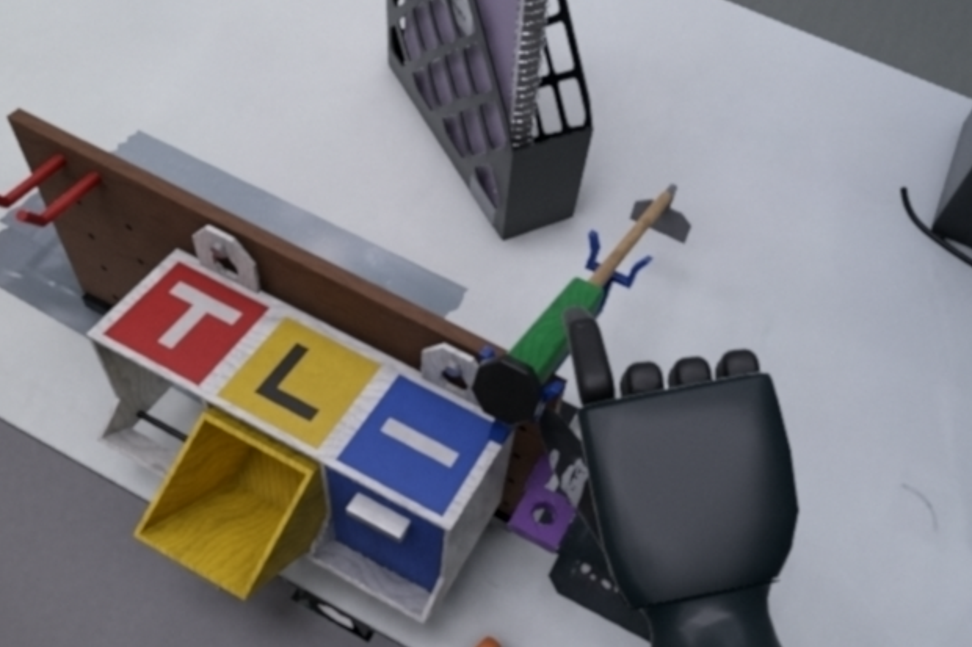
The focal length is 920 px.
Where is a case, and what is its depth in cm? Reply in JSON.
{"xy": [193, 309], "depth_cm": 53.6}
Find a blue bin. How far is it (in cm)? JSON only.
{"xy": [420, 555], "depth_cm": 52.2}
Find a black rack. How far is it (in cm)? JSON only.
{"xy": [549, 166], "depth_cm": 74.0}
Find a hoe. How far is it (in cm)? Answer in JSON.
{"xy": [497, 389], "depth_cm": 42.9}
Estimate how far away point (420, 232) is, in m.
0.78
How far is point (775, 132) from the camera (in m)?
0.93
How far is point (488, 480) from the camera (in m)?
0.52
